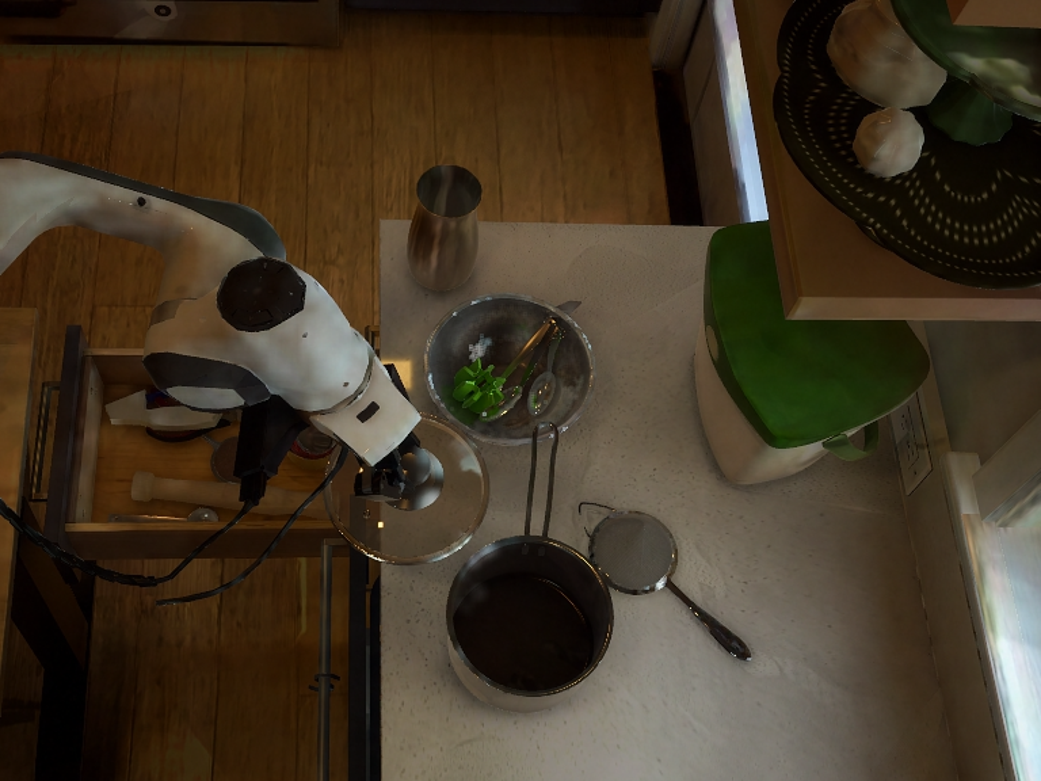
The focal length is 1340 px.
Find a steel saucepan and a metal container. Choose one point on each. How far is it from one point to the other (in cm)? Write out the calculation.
Steel saucepan: pixel (518, 639), depth: about 146.0 cm
Metal container: pixel (439, 240), depth: about 156.4 cm
Offset across the image: about 45.6 cm
Depth offset = 156.4 - 146.0 = 10.4 cm
Straight-line distance = sqrt(offset across the image^2 + depth offset^2) = sqrt(45.6^2 + 10.4^2) = 46.8 cm
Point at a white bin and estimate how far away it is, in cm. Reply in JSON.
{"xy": [847, 383], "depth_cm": 140.1}
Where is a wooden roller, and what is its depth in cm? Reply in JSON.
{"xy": [141, 483], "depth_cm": 178.7}
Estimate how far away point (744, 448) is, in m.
1.47
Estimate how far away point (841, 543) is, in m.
1.56
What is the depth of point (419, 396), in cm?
159.1
